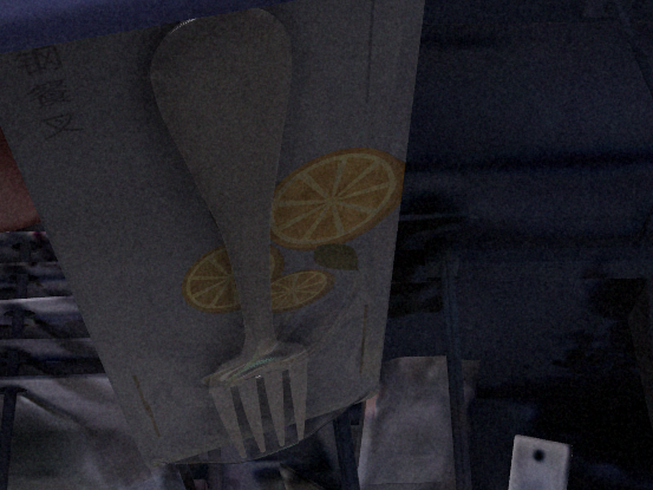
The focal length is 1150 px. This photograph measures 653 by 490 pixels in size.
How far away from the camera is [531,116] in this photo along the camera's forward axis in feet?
2.41

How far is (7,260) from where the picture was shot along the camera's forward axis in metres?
0.51

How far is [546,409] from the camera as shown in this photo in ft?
3.83

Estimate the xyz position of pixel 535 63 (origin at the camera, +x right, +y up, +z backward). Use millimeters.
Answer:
(126, 110, -686)

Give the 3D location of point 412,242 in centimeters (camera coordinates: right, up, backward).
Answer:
(6.6, 0.2, -88.3)

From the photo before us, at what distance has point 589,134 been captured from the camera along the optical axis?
0.76 metres

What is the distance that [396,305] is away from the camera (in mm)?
981

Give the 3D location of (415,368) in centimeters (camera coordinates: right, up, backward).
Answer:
(8.3, -11.5, -107.5)

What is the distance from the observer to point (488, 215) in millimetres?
848

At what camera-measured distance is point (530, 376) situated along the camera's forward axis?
112.9 cm

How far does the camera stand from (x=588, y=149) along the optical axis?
0.77m

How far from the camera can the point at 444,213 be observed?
84.4 centimetres
